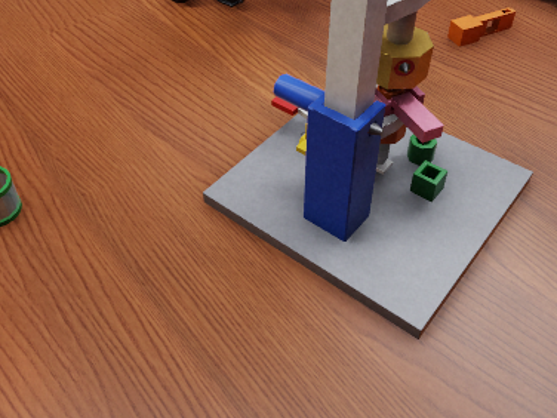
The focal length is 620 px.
Which is closer to where the photo was taken from, point <104, 9> or point <123, 395>?
Answer:
The nearer one is point <123, 395>.
distance camera point <282, 129>
Answer:
I'd estimate 56.1 centimeters.
which of point <329, 62> and point <36, 160> does the camera see from farther away
Answer:
Point <36, 160> is farther.
How far apart are point <36, 160> and point <123, 395> in real space, point to point?
Answer:
I get 24.8 centimeters.
How far is point <104, 9> away from point <282, 129>?
Answer:
Best guess: 32.5 centimeters.
I want to know how far point <329, 62> is from point <325, 304>.
Answer:
Straight line: 17.4 centimeters.
What is the depth value of point <83, 359>?
Answer:
42.3 centimeters.
